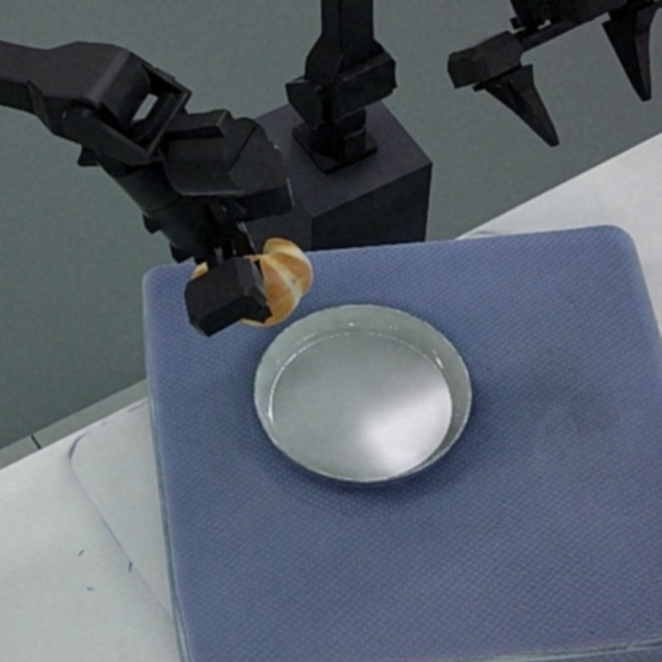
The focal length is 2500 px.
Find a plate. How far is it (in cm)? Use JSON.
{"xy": [393, 396], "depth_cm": 210.5}
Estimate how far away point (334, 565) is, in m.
2.014
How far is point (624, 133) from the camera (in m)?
3.393
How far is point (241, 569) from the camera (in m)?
2.018
